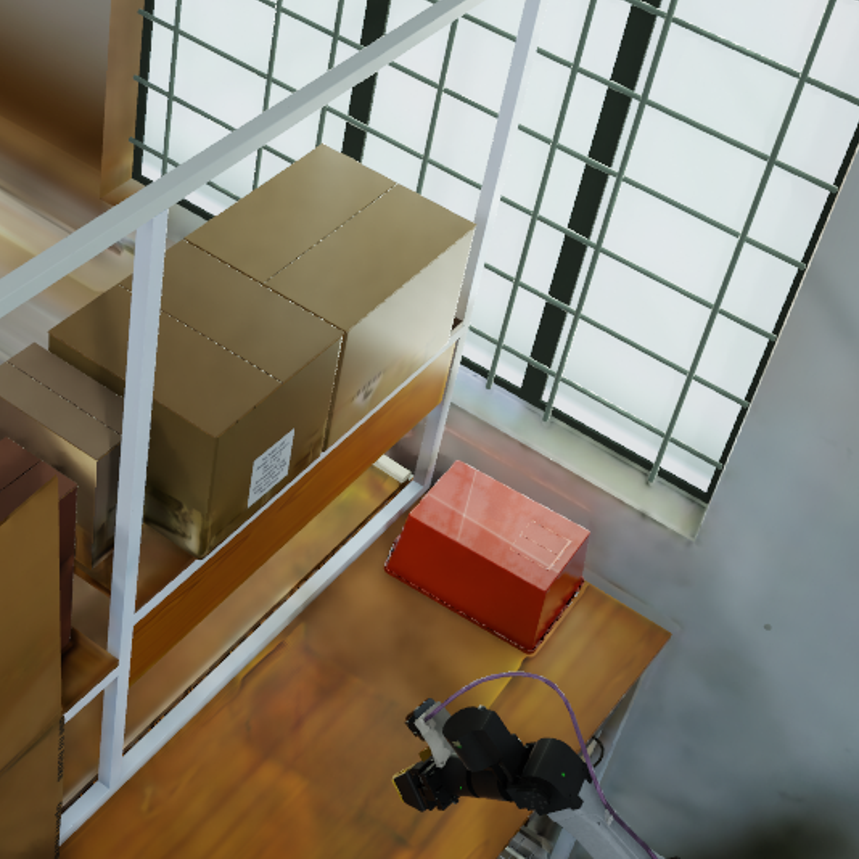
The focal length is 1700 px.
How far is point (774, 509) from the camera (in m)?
2.897
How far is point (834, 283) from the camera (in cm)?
261.0
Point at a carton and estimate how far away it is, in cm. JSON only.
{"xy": [396, 256], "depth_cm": 264.3}
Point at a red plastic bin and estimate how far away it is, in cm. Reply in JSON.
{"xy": [517, 584], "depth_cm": 293.2}
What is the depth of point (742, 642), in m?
3.094
